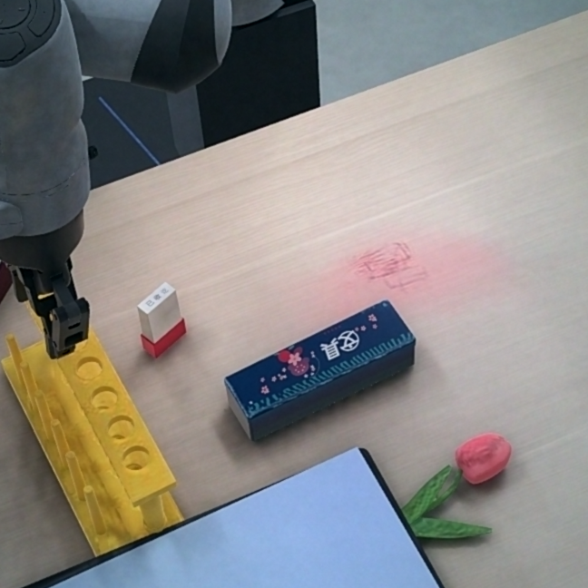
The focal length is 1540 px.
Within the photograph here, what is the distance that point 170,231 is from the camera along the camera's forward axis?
4.689ft

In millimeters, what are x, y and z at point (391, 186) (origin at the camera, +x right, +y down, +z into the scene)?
(92, -101, 1449)

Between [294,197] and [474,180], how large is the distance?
17.0 centimetres

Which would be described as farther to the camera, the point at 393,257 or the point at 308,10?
the point at 308,10

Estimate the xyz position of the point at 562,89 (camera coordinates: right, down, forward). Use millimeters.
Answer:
(263, -201, 1512)

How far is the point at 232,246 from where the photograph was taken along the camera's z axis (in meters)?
1.416

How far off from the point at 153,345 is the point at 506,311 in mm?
312

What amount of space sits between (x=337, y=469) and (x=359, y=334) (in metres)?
0.122

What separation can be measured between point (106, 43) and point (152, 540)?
0.414 meters

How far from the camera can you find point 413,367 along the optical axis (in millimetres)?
1330

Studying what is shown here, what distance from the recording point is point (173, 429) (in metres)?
1.303

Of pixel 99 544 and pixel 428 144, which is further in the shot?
pixel 428 144

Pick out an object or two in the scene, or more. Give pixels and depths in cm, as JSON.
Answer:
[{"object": "dark blue box", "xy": [372, 355], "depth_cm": 129.1}, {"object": "yellow test tube rack", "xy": [84, 399], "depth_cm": 121.9}, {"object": "pink tulip", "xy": [489, 455], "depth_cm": 123.8}]

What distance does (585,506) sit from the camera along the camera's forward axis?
1.244 m

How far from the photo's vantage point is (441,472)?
1240 mm

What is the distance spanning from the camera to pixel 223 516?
1.230 meters

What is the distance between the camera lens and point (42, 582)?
120.4 centimetres

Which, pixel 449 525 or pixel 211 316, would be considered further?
pixel 211 316
